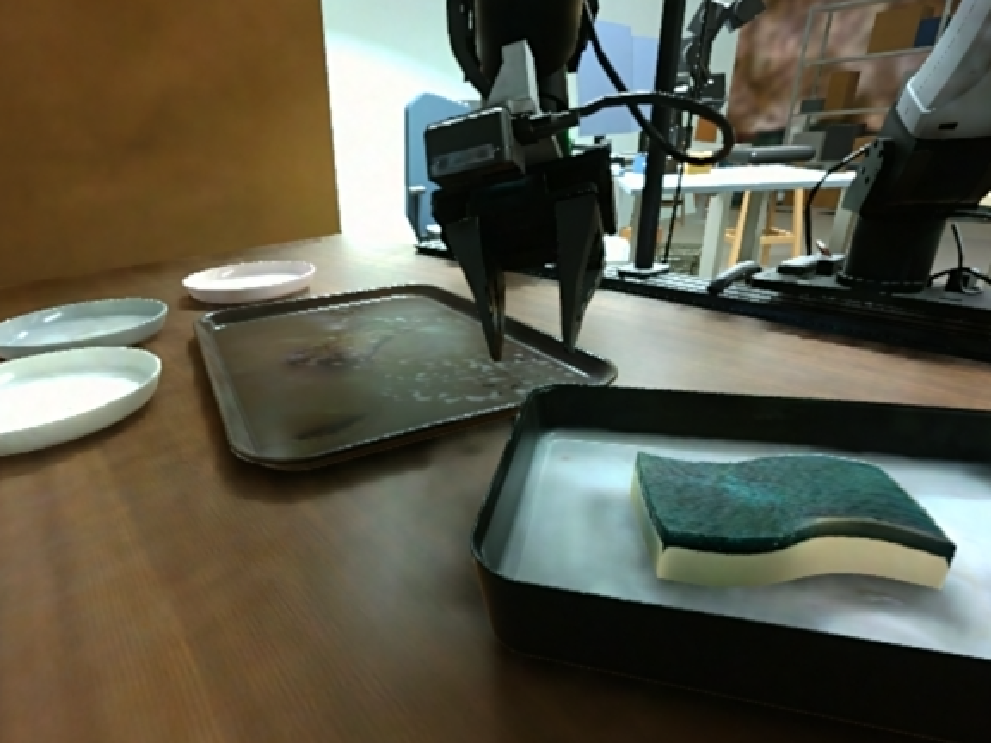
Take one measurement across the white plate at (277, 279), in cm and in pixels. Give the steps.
Physical size ≈ 17.0 cm
Opposite edges: (186, 288), (312, 276)
Apparent size = √((312 - 186)² + (288 - 276)²) = 127 px
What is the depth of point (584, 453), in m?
0.339
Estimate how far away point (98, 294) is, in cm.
87.7
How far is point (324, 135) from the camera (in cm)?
122.1
